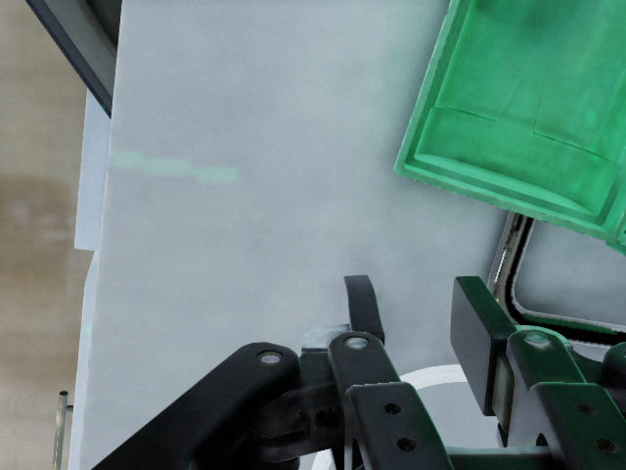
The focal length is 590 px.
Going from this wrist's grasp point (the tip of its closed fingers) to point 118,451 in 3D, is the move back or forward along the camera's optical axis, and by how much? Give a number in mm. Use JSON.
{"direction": "back", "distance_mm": 79}

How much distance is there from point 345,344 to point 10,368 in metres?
0.884

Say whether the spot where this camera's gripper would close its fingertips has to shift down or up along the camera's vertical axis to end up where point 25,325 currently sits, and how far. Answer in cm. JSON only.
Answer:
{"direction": "down", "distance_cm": 10.9}

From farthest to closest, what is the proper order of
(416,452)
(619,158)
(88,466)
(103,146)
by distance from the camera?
1. (103,146)
2. (88,466)
3. (619,158)
4. (416,452)

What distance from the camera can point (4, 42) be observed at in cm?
72.0

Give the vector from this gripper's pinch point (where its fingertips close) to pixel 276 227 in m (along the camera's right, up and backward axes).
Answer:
(-0.042, 0.023, -0.053)

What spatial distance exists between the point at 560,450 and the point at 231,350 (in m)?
0.166

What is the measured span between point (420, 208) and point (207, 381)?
14.5cm

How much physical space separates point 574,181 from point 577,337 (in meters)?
0.075

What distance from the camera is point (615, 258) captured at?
0.266 meters

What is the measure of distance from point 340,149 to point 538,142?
7.5 cm

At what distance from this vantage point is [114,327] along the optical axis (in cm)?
22.4

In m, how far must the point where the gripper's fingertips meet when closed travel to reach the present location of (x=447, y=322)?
0.093

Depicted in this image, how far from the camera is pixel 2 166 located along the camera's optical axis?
2.520 feet

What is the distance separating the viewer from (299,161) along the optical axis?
21.8cm

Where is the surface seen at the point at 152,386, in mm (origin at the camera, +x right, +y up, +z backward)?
(-64, -60, -236)

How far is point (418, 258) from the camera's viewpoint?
24.3cm

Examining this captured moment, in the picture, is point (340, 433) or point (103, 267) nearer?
point (340, 433)

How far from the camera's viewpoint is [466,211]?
24.0 cm

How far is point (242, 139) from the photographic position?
0.690 feet

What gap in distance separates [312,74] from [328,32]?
1.5cm

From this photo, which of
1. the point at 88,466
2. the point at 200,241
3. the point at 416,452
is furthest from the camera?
the point at 88,466

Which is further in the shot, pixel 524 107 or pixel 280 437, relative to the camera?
pixel 524 107

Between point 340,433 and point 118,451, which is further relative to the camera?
point 340,433

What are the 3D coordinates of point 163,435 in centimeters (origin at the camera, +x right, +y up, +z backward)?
(-2.4, -3.2, -9.6)

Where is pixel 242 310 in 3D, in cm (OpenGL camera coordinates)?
(-2.8, -3.0, -23.4)

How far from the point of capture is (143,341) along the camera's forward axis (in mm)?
229
